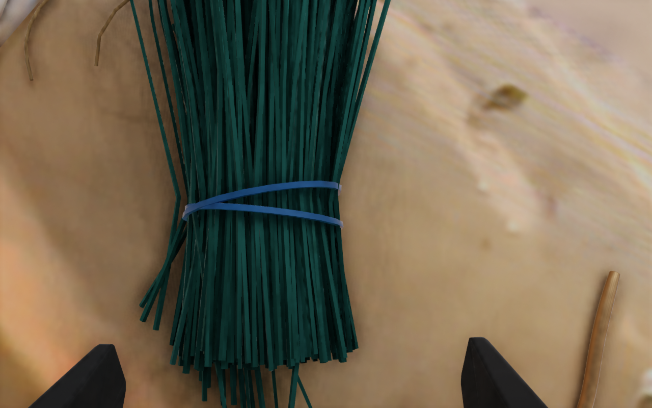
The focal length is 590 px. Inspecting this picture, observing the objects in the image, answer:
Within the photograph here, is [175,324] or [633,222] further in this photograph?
[633,222]

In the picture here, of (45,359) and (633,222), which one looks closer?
(45,359)

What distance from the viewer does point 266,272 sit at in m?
0.128

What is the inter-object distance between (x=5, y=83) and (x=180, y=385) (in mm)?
97

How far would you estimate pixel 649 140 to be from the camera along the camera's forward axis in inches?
8.09

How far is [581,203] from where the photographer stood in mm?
196

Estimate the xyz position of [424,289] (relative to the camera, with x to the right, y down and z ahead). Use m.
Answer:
(0.030, 0.026, 0.180)

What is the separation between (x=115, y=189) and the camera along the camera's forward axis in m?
0.166

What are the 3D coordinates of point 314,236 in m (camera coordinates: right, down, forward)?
(-0.003, 0.007, 0.134)

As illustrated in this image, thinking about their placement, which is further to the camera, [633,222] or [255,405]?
[633,222]

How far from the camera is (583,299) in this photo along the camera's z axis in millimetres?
190

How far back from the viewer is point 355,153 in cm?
18.2

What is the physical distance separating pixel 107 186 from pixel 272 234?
2.45 inches

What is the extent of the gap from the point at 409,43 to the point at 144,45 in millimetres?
83

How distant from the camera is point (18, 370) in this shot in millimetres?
154

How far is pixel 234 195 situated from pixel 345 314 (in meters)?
0.039

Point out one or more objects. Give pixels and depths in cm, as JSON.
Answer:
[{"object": "thin brown strand", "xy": [26, 37], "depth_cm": 16.6}]

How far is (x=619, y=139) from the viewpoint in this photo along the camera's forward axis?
0.203 meters
